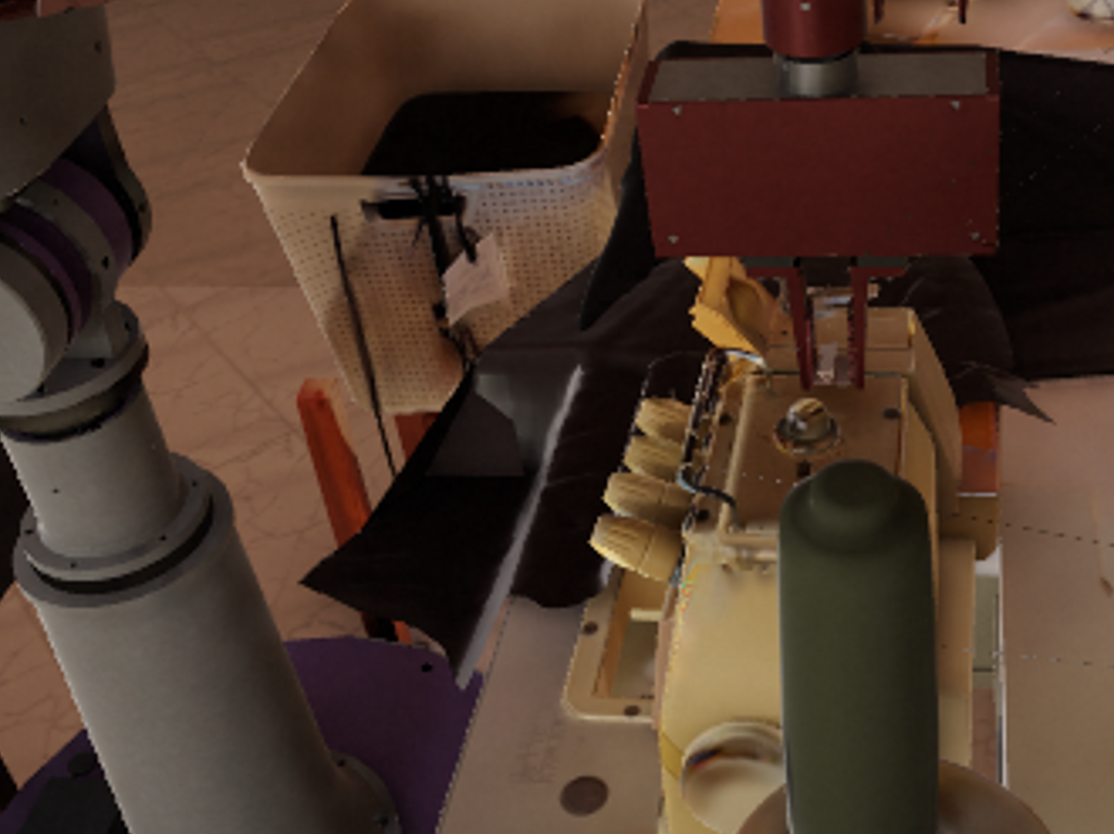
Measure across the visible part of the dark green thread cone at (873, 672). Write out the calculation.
Actual size ≈ 5.1 cm
Endpoints: (780, 675), (937, 671)
Size in the image = √((937 - 780)² + (675 - 671)²) = 157 px
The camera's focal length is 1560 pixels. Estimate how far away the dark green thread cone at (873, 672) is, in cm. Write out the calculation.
Distance = focal length · actual size / size in the image = 1560 · 5.1 / 157 = 50.7 cm
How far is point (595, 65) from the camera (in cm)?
183.3
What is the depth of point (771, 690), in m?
0.732
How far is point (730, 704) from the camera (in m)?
0.737
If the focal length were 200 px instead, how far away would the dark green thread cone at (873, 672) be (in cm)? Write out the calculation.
Distance = focal length · actual size / size in the image = 200 · 5.1 / 157 = 6.5 cm
